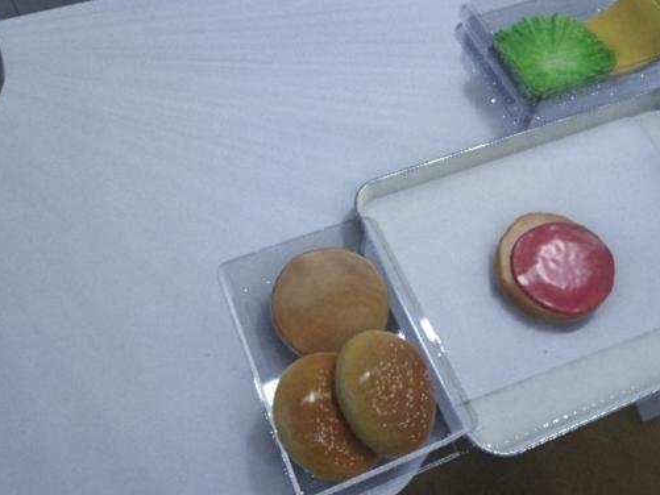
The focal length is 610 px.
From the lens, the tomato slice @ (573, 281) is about 500 mm away.
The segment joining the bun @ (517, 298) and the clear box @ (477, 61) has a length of 240 mm.
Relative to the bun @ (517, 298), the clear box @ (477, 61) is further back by 89 mm.
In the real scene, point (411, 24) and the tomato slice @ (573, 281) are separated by 350 mm, point to point.
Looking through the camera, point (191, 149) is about 592 mm away.
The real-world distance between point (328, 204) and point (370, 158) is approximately 68 mm.
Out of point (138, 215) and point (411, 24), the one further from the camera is point (411, 24).
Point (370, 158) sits 592 mm from the camera.
